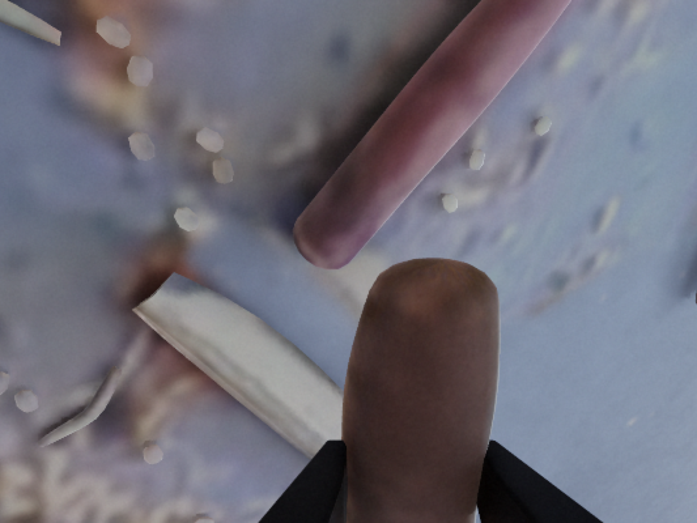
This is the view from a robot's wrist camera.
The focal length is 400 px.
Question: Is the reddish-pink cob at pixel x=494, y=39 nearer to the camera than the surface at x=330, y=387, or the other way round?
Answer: The reddish-pink cob at pixel x=494, y=39 is nearer the lens.

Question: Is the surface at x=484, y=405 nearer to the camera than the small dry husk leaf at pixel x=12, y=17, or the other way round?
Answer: The surface at x=484, y=405 is nearer the lens.

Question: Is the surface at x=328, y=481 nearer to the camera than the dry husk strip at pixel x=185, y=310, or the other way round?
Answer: The surface at x=328, y=481 is nearer the lens.

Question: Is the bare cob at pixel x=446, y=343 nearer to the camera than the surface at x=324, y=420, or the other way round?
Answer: The bare cob at pixel x=446, y=343 is nearer the lens.

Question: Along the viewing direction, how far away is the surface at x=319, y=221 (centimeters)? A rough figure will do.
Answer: I'd say 14 centimeters.

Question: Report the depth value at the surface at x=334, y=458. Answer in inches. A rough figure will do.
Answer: 3 inches, roughly.

